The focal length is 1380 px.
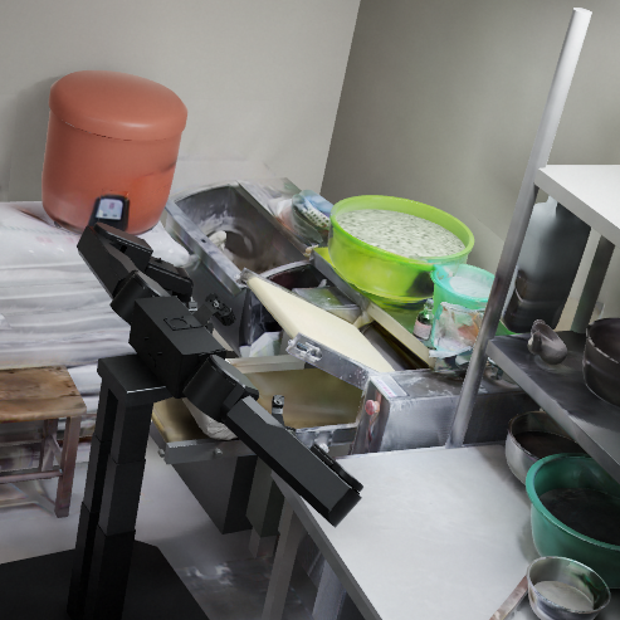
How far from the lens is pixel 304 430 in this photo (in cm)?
354.8

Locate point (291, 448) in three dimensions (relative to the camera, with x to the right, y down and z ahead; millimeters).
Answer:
(-40, 293, 2918)

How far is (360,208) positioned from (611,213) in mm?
1196

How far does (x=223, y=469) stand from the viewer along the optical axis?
14.093 ft

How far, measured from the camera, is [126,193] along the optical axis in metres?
4.12

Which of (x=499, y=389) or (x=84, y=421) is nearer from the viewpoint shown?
(x=499, y=389)

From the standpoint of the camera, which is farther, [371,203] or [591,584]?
[371,203]

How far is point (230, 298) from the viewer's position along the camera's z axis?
13.734ft

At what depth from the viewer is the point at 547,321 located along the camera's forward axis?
3.44 metres

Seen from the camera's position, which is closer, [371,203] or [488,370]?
[488,370]

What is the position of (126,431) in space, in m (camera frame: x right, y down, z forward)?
(-0.421, 0.280, 3.159)

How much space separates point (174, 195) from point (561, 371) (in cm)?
168.6

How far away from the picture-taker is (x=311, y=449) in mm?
2988

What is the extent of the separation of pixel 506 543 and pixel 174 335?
35.72 inches

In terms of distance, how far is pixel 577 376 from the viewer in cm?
330.9

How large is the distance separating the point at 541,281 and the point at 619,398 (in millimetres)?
353

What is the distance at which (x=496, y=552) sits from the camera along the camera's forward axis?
3.16m
